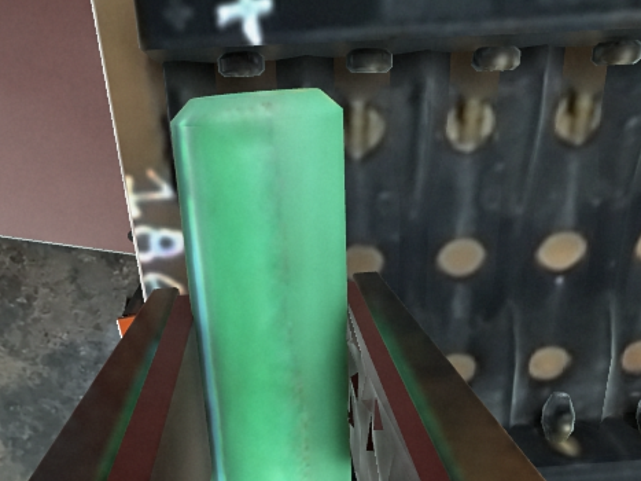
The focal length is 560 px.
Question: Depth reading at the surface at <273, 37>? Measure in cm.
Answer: 8.5

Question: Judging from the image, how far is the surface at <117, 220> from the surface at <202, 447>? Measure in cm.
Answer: 55.1

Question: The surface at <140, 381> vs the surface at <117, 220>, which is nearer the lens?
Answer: surface at <140, 381>

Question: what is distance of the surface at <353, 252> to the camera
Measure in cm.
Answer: 11.2

